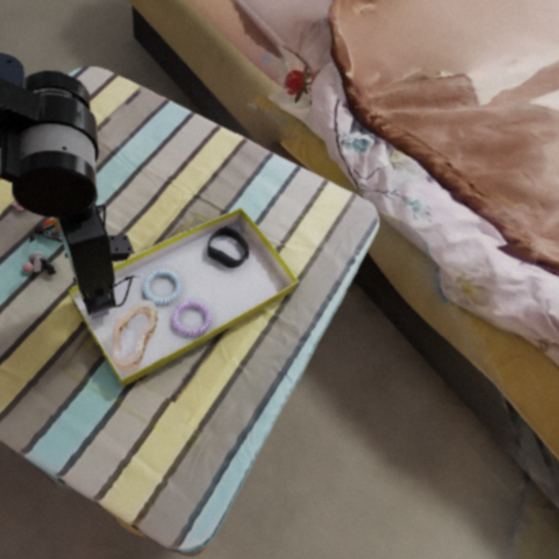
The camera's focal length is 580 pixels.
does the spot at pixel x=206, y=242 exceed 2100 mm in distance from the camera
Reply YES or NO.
NO

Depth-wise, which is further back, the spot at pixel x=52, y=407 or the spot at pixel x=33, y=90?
the spot at pixel x=52, y=407

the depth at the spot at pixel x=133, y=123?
975 mm

